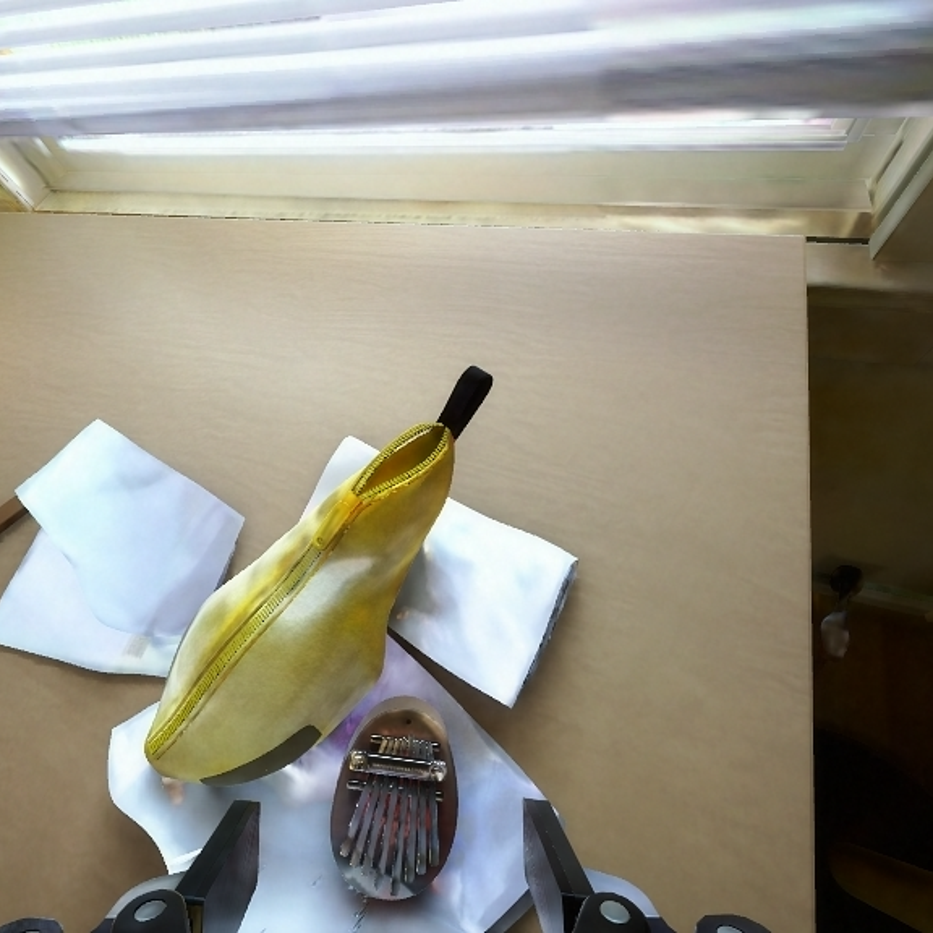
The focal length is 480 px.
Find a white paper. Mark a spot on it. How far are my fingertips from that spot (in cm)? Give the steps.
Where the fingertips would meet: at (394, 821), depth ~ 13.9 cm
White paper: at (114, 506), depth ~ 31.7 cm
Forward = object depth - fingertip depth = 31.7 - 13.9 = 17.8 cm
Right of the fingertips ~ -19.1 cm
Down from the fingertips ~ -7.6 cm
Distance = sqrt(forward**2 + right**2 + down**2) = sqrt(17.8**2 + (-19.1)**2 + (-7.6)**2) = 27.2 cm
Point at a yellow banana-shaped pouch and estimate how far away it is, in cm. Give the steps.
Position in the image: (321, 650)
Edges: (287, 532), (385, 643)
Size in pixels = sqrt((385 - 287)**2 + (643 - 532)**2) = 148 px
Real size ~ 7.1 cm
Depth = focal length * real size / size in pixels = 480 * 7.1 / 148 = 23.0 cm
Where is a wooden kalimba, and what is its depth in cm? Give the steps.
Position in the image: (376, 810)
Edges: (333, 797), (458, 797)
Size in pixels = 458 - 333 = 125 px
Real size ~ 5.2 cm
Depth = focal length * real size / size in pixels = 480 * 5.2 / 125 = 20.0 cm
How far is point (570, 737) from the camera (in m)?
0.223
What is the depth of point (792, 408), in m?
0.275
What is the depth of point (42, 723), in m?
0.276
